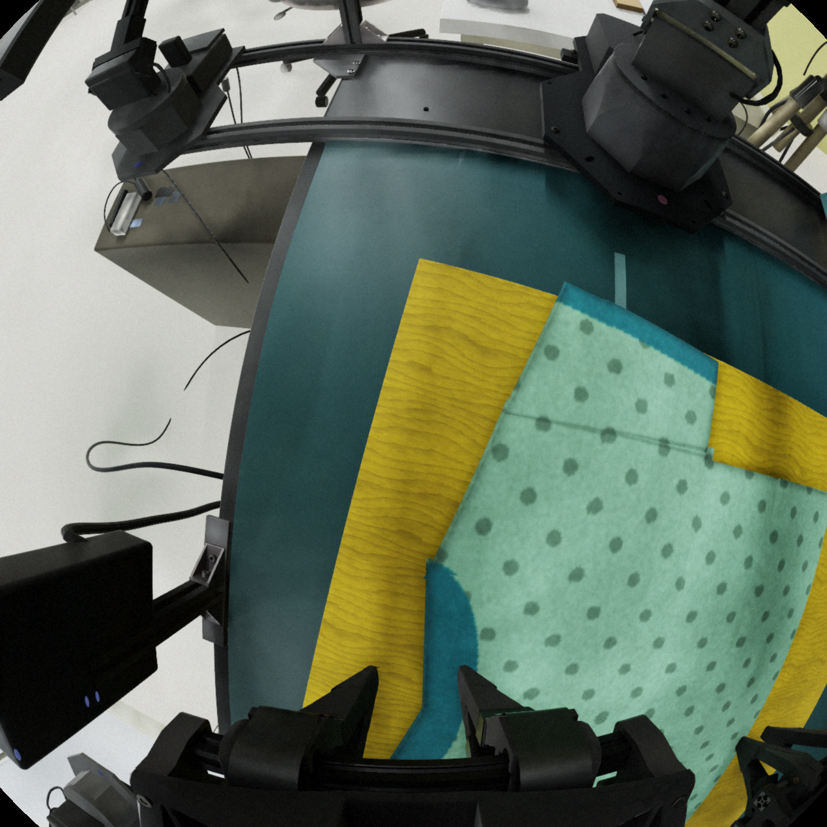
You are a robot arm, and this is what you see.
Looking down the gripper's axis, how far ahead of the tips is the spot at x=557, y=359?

0.9 cm

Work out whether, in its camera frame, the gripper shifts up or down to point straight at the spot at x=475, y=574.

Up

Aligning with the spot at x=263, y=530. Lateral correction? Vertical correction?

Left 11.9 cm and up 5.2 cm

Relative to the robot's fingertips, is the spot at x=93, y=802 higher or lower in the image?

Lower

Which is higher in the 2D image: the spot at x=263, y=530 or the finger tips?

The spot at x=263, y=530

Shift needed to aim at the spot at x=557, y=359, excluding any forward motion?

Right 6.9 cm and up 15.7 cm

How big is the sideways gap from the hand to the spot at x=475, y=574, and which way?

Right 2.8 cm

